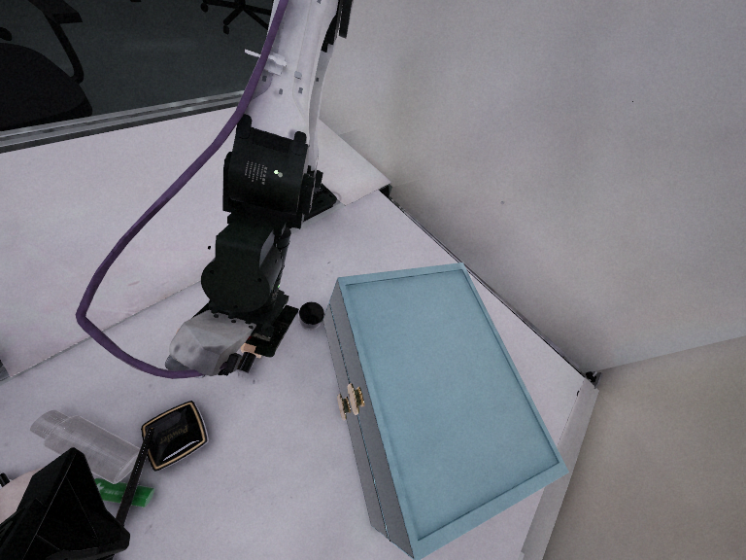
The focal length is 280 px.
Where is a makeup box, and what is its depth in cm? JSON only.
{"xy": [468, 457], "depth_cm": 34.4}
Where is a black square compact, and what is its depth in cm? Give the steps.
Pixel: (170, 426)
Edge pixels: (162, 413), (184, 457)
Apparent size = √((184 - 162)² + (457 - 413)²) = 49 px
Real size ≈ 6.8 cm
Distance from the camera = focal length · real size / apparent size = 280 · 6.8 / 49 = 38.9 cm
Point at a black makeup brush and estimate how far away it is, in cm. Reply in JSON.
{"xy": [137, 468], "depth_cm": 34.7}
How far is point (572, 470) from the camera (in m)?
0.540
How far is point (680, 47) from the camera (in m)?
0.366
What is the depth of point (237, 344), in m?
0.293
